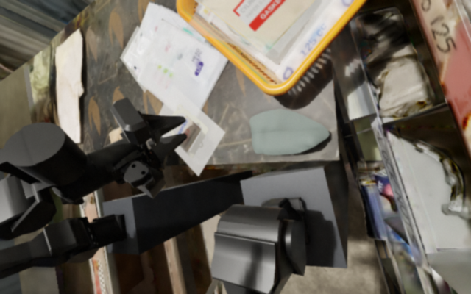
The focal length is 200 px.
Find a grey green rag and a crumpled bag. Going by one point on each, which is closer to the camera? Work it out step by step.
Grey green rag: pixel (275, 134), depth: about 31.1 cm
Crumpled bag: pixel (377, 52), depth: about 34.4 cm
Depths: 31.1 < 34.4
Closer to the camera: grey green rag
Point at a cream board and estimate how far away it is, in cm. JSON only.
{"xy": [68, 104], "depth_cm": 66.3}
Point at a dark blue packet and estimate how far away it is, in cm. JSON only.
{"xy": [372, 230], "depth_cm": 52.8}
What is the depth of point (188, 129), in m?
0.408
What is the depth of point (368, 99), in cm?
33.0
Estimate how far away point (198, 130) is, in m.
0.396
